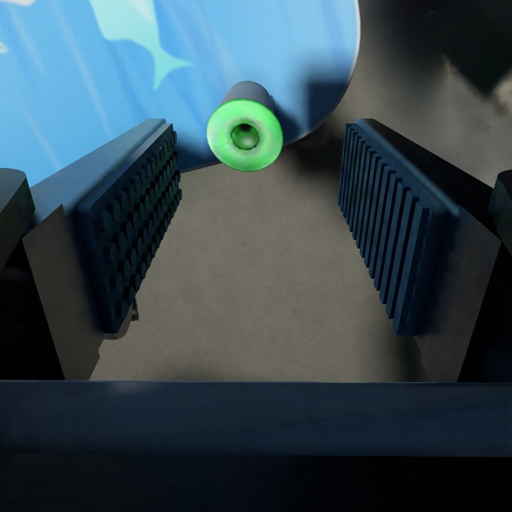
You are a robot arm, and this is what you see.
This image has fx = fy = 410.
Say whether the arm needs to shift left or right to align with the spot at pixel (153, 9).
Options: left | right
left
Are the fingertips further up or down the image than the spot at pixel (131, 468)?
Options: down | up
up
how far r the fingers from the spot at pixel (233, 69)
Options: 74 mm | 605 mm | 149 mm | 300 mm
74 mm
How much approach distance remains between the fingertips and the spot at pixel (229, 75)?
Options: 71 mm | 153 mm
71 mm
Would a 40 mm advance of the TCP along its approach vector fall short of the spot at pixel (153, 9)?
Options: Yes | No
Yes
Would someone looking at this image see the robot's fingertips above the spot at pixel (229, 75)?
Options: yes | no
no
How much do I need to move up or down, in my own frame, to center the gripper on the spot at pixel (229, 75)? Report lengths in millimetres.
16 mm up
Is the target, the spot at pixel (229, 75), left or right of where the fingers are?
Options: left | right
left
